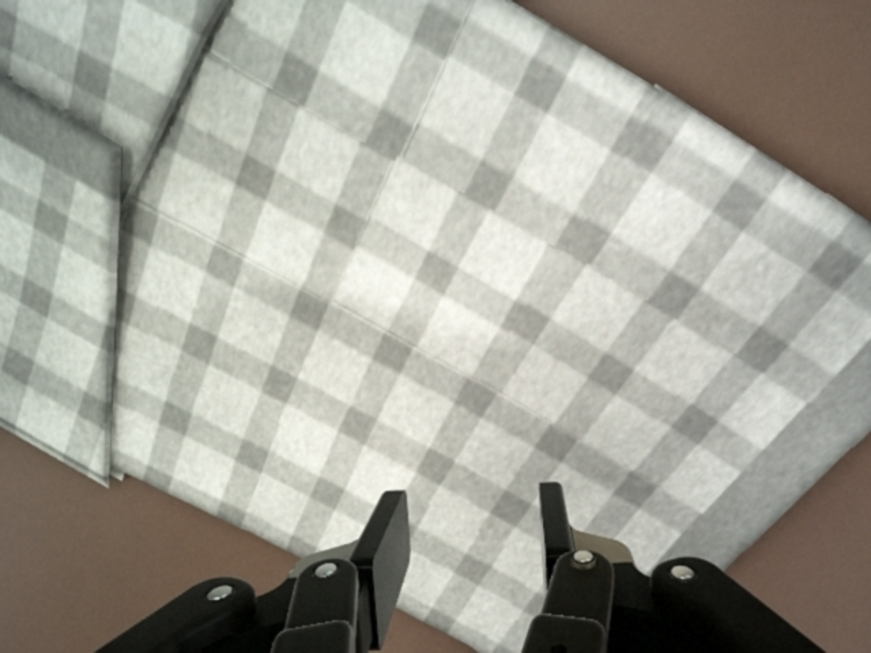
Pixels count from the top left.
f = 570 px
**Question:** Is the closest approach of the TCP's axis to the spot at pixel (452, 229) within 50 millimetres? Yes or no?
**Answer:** No.

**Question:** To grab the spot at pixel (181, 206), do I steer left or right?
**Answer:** Left.

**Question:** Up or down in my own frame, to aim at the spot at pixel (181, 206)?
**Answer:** Up.

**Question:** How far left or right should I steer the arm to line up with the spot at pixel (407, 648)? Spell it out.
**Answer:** Left forty-six millimetres.

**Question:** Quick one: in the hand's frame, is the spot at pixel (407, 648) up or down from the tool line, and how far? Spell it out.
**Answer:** Down one hundred thirty-eight millimetres.

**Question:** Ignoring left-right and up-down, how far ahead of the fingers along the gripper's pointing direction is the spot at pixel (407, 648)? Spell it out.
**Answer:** One hundred twenty-one millimetres.

